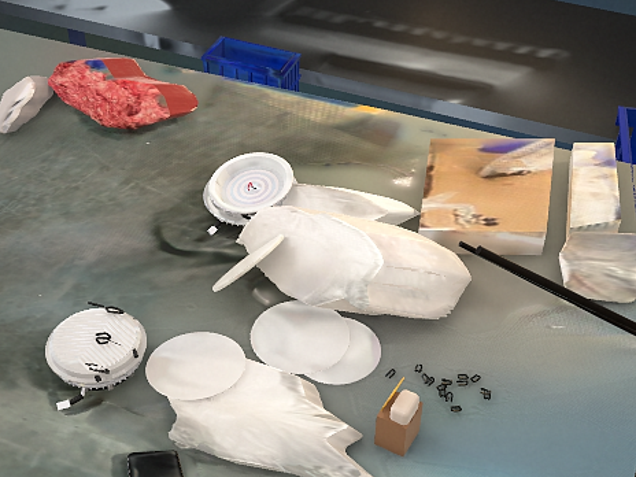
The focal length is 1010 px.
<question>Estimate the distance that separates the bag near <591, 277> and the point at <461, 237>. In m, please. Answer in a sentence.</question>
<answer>They're about 0.26 m apart.</answer>
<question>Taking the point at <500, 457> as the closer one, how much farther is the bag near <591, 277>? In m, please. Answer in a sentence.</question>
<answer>I'd say 0.29 m.</answer>
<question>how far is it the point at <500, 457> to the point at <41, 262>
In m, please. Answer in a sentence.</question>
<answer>It comes to 0.94 m.</answer>
